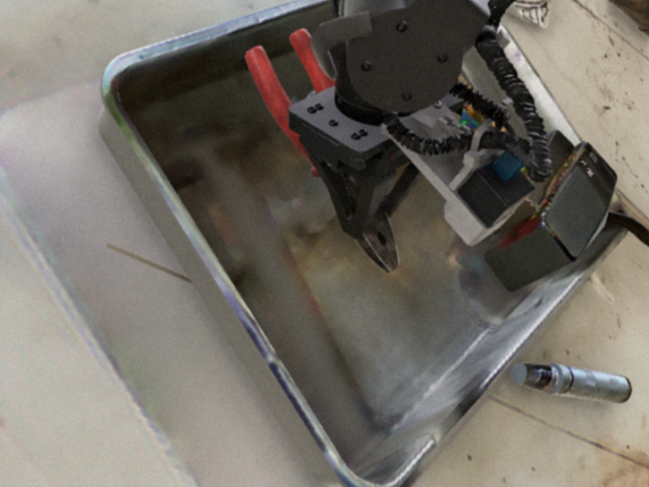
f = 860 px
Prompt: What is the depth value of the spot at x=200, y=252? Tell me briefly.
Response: About 53.4 cm.

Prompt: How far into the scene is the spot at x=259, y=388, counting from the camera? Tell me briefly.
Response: Roughly 57.0 cm from the viewpoint.

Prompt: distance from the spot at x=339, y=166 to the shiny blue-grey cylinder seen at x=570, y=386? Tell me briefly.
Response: About 34.2 cm, straight-line.

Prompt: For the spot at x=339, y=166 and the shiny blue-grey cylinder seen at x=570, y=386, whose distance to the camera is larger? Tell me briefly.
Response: The shiny blue-grey cylinder seen at x=570, y=386, by depth.

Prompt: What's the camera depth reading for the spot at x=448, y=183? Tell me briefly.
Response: I'd estimate 50.6 cm.

